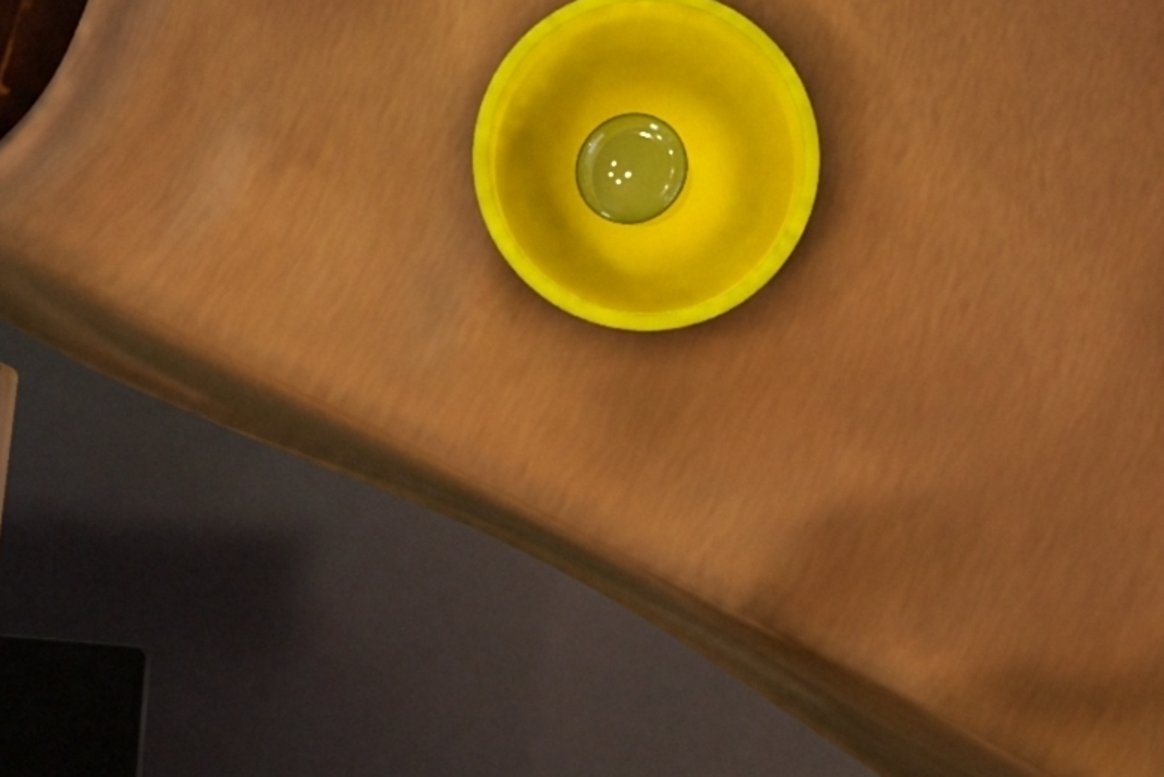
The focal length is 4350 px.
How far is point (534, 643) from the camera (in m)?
1.53
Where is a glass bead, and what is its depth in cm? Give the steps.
Location: (620, 169)
Edges: (591, 208), (672, 127)
Apparent span = sqrt((672 - 591)^2 + (208 - 127)^2) = 115 px
Real span: about 2.1 cm
Depth = focal length * real span / apparent span = 4350 * 2.1 / 115 = 79.4 cm
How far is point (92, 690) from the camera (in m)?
1.46
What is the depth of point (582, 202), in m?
0.78
